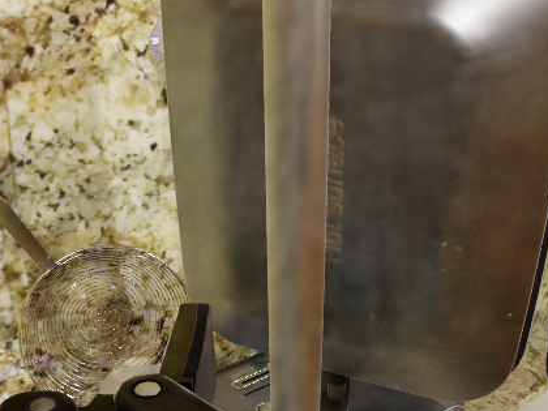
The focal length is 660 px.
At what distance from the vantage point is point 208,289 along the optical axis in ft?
1.388

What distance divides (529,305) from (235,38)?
0.720 ft

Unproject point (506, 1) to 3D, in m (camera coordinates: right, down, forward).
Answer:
(0.103, -0.092, 0.274)

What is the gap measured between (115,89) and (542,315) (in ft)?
2.825

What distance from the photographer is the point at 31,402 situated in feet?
0.342

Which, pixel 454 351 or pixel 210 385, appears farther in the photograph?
pixel 454 351

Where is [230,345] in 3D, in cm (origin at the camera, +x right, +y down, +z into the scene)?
(-4.3, 13.5, 63.5)

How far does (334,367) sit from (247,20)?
22.1cm

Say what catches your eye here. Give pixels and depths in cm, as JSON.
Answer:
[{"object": "sandwich maker", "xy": [449, 108], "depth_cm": 29.5}]

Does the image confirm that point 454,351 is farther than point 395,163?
Yes

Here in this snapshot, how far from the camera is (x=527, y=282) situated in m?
0.335

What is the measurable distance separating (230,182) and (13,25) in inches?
7.41

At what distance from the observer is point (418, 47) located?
11.37 inches

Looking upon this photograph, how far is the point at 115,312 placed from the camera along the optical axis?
0.532 m

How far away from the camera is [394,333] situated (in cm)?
36.1

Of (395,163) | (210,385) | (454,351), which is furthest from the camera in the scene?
(454,351)

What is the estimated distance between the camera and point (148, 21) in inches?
18.37

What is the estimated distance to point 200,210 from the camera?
398mm
